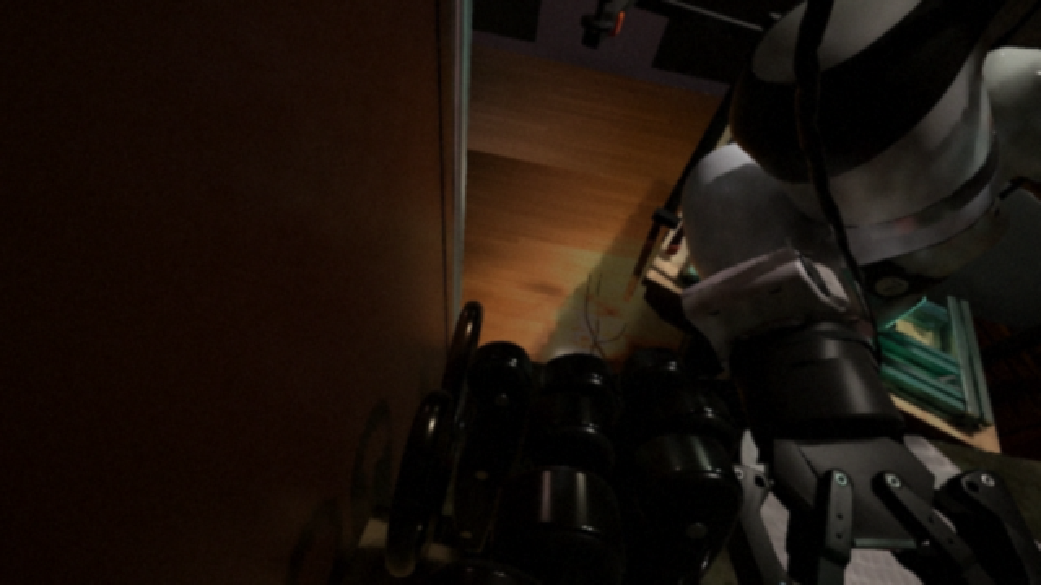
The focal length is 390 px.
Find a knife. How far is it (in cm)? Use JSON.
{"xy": [490, 450], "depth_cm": 13.9}
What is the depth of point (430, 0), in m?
0.15
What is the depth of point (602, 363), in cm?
12.5
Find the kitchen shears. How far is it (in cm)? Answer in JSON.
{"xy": [426, 475], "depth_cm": 8.9}
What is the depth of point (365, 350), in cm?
15.3
